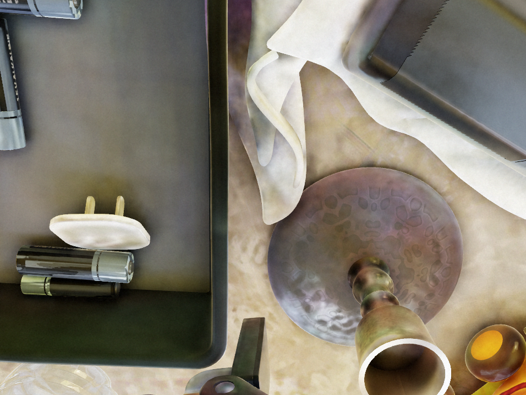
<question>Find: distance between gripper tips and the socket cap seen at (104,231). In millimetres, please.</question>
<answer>around 122 millimetres</answer>
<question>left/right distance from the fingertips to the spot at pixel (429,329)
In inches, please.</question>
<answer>right by 1.5 inches</answer>
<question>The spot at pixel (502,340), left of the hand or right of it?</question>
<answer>right</answer>
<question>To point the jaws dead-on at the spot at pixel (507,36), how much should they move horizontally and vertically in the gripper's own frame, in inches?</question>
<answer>right by 1.3 inches, then up by 3.6 inches</answer>
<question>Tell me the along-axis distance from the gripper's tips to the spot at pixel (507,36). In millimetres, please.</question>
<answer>around 14 millimetres</answer>
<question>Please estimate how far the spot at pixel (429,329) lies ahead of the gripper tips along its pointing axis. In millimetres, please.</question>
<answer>around 78 millimetres</answer>
